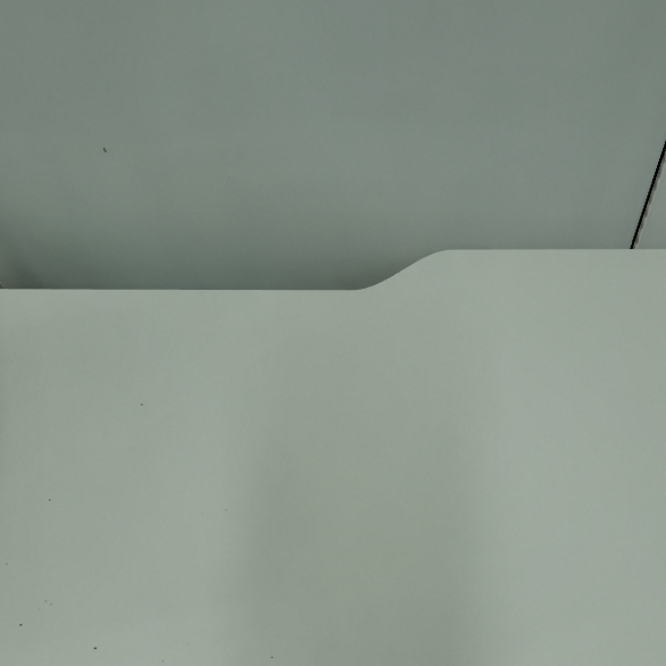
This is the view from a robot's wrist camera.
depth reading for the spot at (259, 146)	19 in
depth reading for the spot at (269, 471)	18 in
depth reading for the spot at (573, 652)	16 in
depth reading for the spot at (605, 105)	17 in
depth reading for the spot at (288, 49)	17 in
